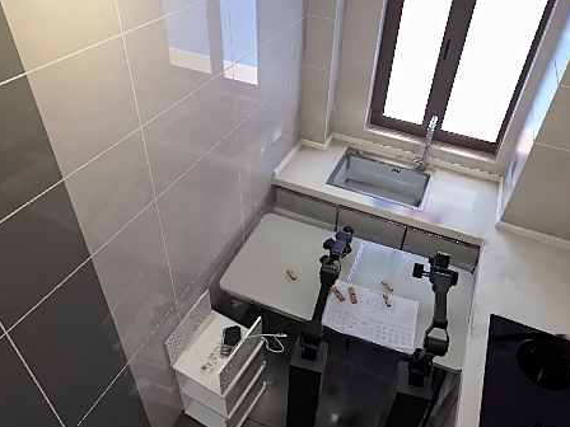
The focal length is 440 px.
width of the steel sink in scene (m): 0.29
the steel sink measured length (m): 0.60
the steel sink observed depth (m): 2.98
